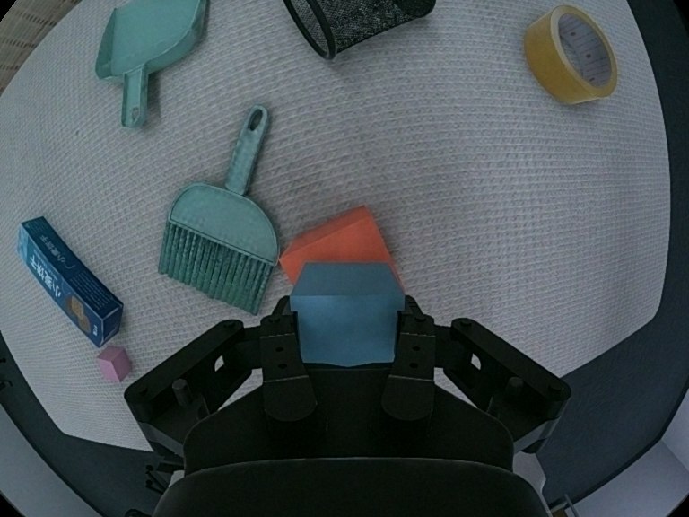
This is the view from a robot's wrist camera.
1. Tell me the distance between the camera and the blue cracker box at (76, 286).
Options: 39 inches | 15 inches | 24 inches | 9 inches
9 inches
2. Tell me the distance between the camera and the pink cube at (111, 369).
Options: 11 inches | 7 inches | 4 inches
11 inches
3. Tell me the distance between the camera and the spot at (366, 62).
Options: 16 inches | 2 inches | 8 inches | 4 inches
8 inches
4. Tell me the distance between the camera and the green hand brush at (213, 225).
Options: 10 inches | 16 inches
10 inches
